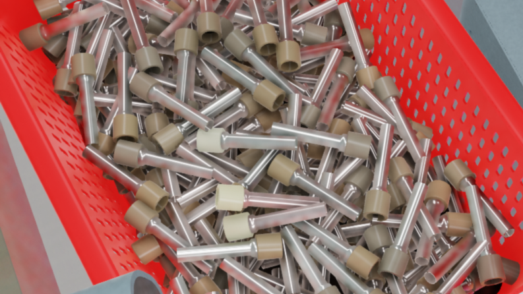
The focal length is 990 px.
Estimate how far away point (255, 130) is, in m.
0.894
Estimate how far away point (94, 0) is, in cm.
91.9
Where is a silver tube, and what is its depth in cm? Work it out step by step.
Pixel: (247, 228)
Endpoints: (224, 229), (326, 208)
Apparent span = √((326 − 224)² + (229 − 208)²) = 104 px
Real span ≈ 8.7 cm
Distance from the camera = focal length × real span ÷ apparent span = 990 × 8.7 ÷ 104 = 82.8 cm
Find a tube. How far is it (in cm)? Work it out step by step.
Pixel: (135, 155)
Endpoints: (114, 150), (212, 172)
Apparent span = √((212 − 114)² + (172 − 150)²) = 100 px
Real span ≈ 8.6 cm
Distance from the camera = focal length × real span ÷ apparent span = 990 × 8.6 ÷ 100 = 85.1 cm
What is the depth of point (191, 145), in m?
0.850
